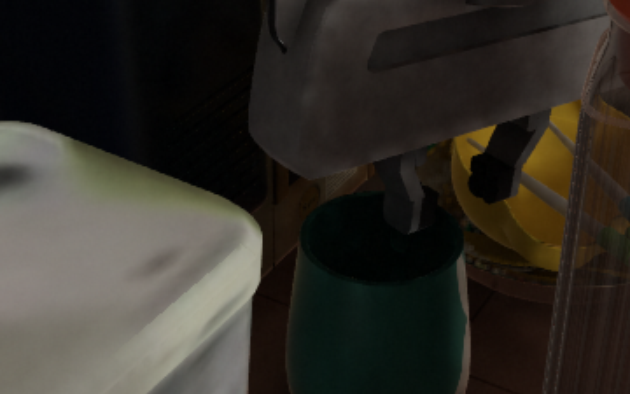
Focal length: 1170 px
As far as I can tell, the surface at (x=473, y=359) is 560 mm from the camera.
The surface at (x=293, y=42) sits 409 mm from the camera.
The Euclidean distance from the surface at (x=69, y=202) to the white training chopsticks @ (x=531, y=184) measures 340 mm.
Along the camera's viewing axis, the surface at (x=359, y=4) is 403 mm out.
The image puts the white training chopsticks @ (x=531, y=184) at a depth of 595 mm.
Seen from the camera, the surface at (x=13, y=153) lies at a depth of 322 mm.
The z-distance from the camera to the surface at (x=98, y=321) is 264 mm.
